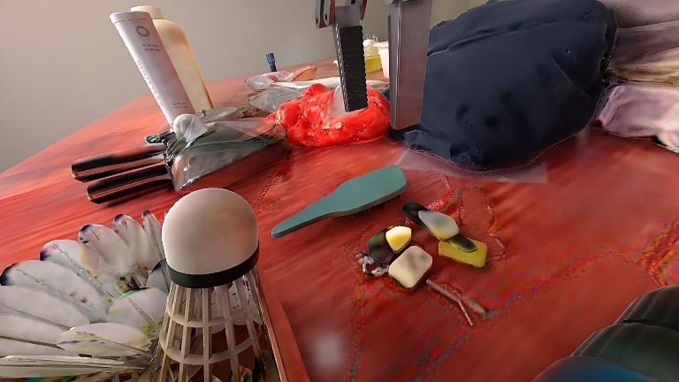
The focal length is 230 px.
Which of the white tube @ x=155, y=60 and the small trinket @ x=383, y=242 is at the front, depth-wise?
the small trinket

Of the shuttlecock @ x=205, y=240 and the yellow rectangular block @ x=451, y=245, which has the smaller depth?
the shuttlecock

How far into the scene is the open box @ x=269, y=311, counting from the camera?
7.5 centimetres

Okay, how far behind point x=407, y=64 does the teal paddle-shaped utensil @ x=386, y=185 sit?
7.9 centimetres

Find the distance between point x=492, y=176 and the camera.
23.4 centimetres

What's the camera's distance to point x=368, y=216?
21.0 centimetres

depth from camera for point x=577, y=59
24.3 centimetres

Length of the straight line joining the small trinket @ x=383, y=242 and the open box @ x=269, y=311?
11.5 centimetres

